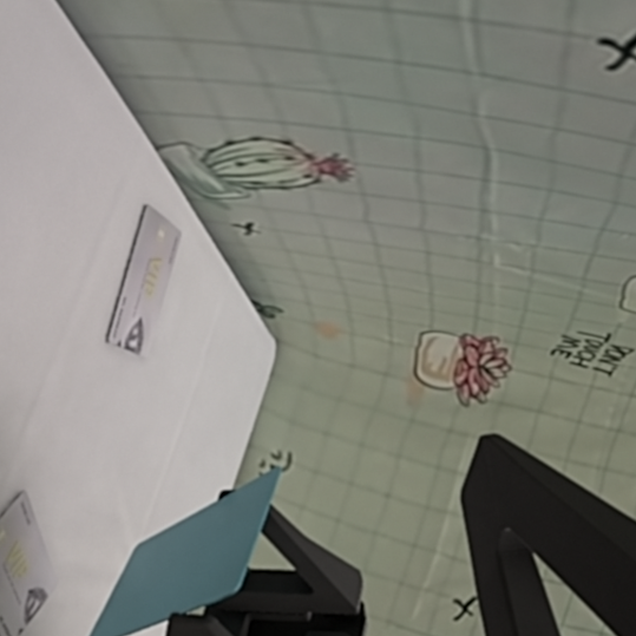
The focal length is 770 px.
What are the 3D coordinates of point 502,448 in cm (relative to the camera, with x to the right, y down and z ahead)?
(2.7, 1.9, 10.9)

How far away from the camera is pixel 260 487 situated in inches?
9.88

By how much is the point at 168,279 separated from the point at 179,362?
74 mm

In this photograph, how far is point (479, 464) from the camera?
0.116 m

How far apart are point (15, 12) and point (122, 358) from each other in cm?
22.2

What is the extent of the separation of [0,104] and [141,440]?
10.32 inches

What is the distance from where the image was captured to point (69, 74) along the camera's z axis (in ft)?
1.144

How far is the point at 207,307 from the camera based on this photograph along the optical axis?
0.561 m

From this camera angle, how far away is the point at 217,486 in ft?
2.155

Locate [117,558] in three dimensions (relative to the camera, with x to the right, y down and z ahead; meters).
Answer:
(-0.134, 0.167, 0.496)

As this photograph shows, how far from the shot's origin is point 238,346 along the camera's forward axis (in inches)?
25.19

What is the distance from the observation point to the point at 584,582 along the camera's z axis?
8.6 cm

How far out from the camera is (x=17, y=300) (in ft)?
1.126
